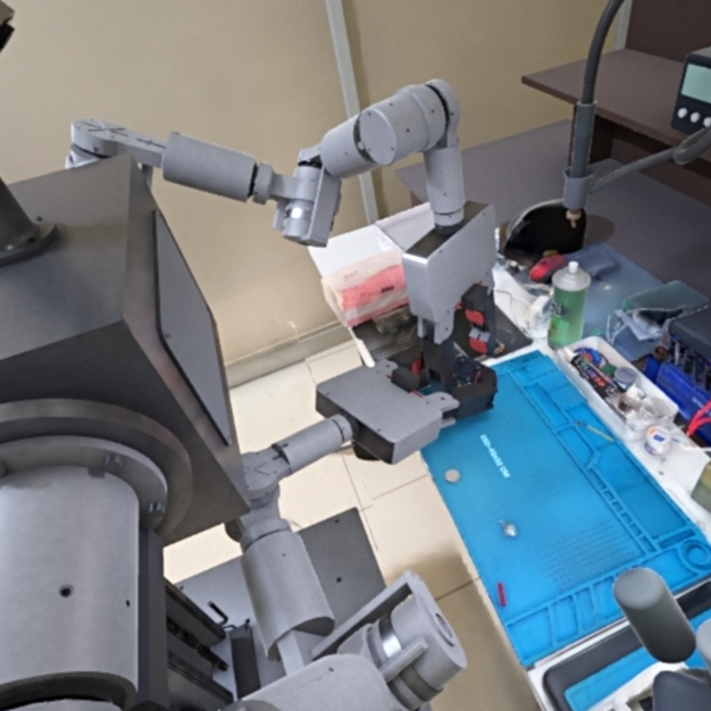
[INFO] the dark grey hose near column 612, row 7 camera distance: 27 inches
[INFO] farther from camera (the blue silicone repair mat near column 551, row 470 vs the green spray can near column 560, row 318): The green spray can
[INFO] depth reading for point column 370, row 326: 45 inches
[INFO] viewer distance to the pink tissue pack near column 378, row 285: 44 inches
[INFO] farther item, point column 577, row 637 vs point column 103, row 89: Point column 103, row 89
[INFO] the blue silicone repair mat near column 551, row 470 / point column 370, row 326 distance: 20 inches
